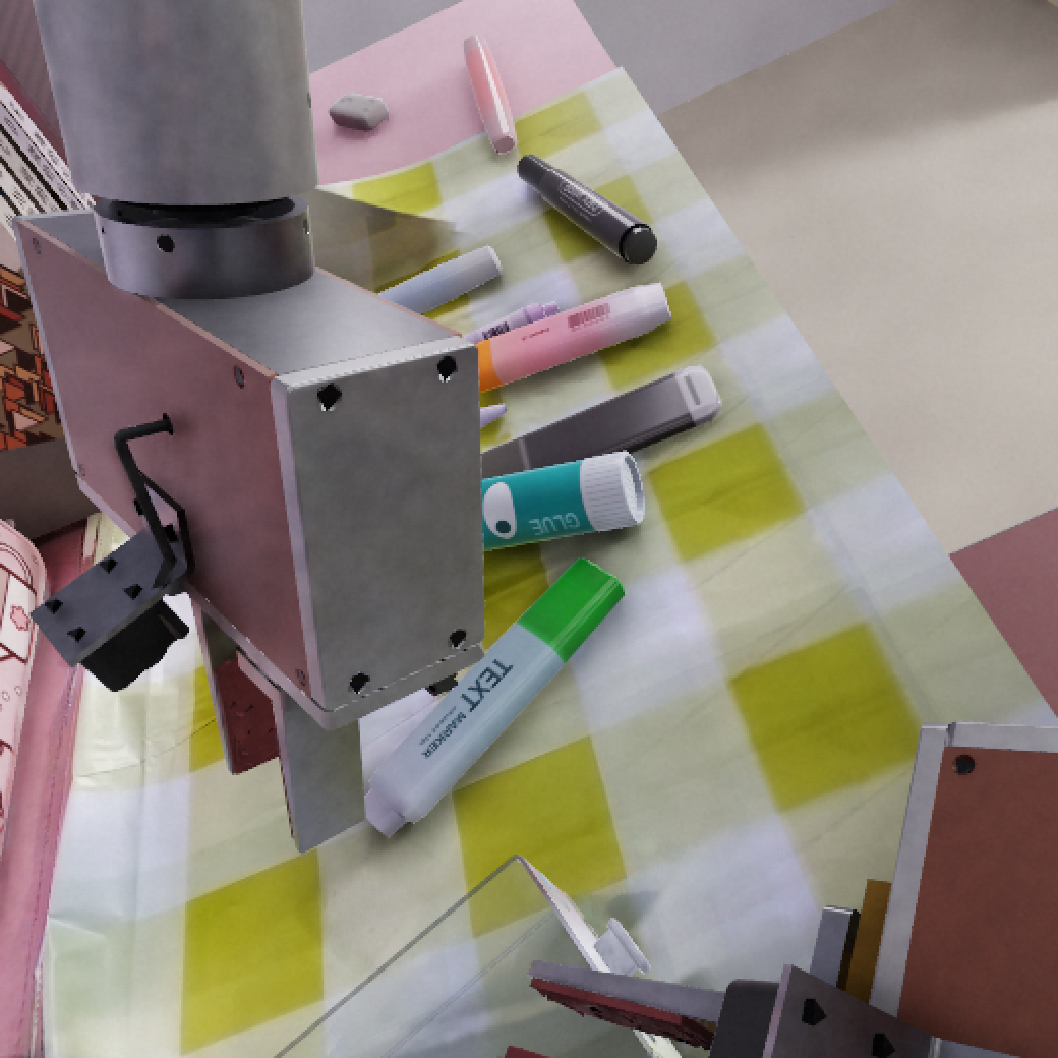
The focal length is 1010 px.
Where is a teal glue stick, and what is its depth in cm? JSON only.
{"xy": [556, 493], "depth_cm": 39.3}
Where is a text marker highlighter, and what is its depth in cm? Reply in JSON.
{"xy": [460, 733], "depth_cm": 35.7}
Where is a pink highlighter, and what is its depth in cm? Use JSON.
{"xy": [495, 359], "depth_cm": 47.7}
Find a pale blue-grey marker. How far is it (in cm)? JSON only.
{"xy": [422, 296], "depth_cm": 52.9}
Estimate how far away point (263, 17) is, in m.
0.20
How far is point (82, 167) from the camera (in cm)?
21.1
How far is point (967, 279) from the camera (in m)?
1.44
